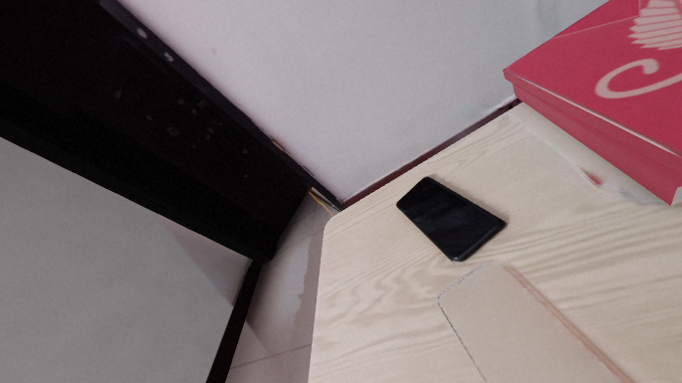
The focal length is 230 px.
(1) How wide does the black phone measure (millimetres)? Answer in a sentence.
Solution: Side to side, the width of the black phone is about 79 millimetres.
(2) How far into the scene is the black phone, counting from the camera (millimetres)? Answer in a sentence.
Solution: From the lens, the black phone is about 311 millimetres away.
